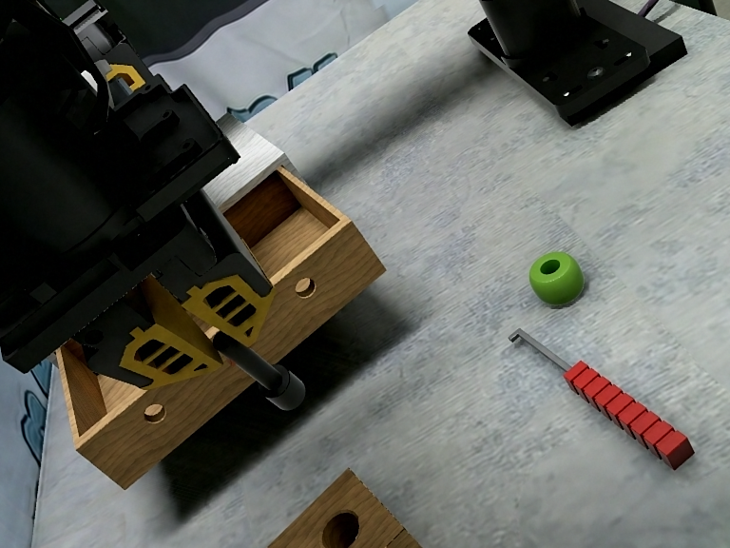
Estimate depth: the green bead near (552, 289).
A: 44 centimetres
B: 24 centimetres
C: 7 centimetres
D: 13 centimetres
-> A: 44 centimetres
am i right that the hook near (589, 382) is further from camera than point (80, 61)
A: Yes
B: No
-> A: Yes
How far back from the lens is the pin near (279, 378)?
A: 35 centimetres
B: 58 centimetres
C: 13 centimetres
D: 21 centimetres
-> A: 35 centimetres
Guess how far point (283, 240) is from the lens.
A: 55 centimetres
B: 29 centimetres
C: 103 centimetres
-> A: 55 centimetres
Along the viewing direction, how far away is point (370, 528)?
A: 34 centimetres
B: 9 centimetres
C: 17 centimetres
D: 69 centimetres
-> A: 34 centimetres
Is it point (649, 431) or point (264, 480) that's closer to the camera?
A: point (649, 431)
B: point (264, 480)
-> A: point (649, 431)
camera to point (28, 11) distance pls
A: 36 centimetres
B: 21 centimetres
-> B: 21 centimetres
Has point (304, 294) got more than 100 centimetres of space between it and the camera?
A: No
B: Yes
-> A: No
